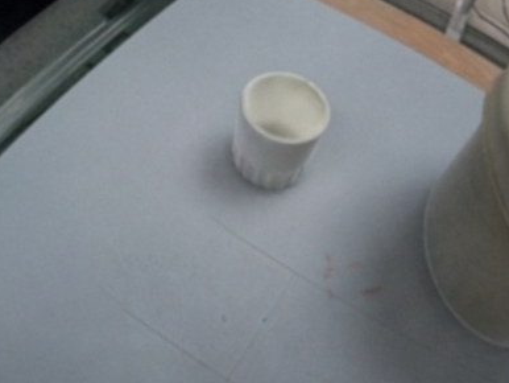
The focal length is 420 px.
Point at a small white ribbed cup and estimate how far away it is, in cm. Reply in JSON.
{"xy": [284, 144], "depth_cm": 27.2}
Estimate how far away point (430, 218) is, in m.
0.285
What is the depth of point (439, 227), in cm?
26.7
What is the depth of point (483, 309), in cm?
22.8
